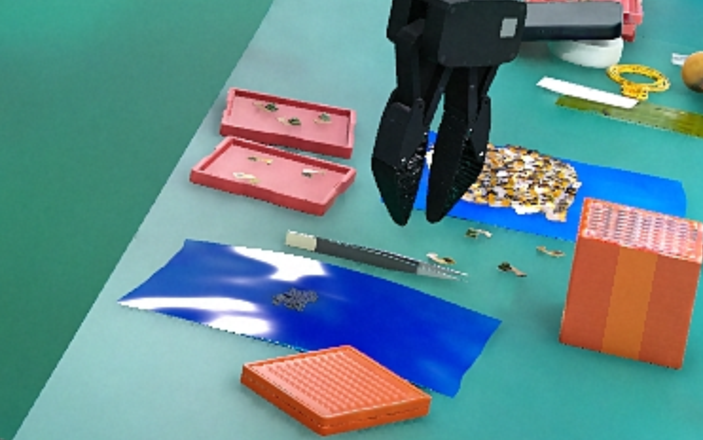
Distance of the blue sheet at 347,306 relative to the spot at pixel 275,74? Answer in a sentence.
The Euclidean distance from the spot at pixel 275,74 to the blue sheet at 347,306 measures 0.52 m.

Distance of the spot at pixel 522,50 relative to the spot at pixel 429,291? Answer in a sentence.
The Euclidean distance from the spot at pixel 429,291 to the spot at pixel 522,50 measures 0.65 m.

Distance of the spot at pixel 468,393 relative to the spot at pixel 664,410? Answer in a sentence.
The Euclidean distance from the spot at pixel 664,410 to the spot at pixel 468,393 measures 0.13 m.

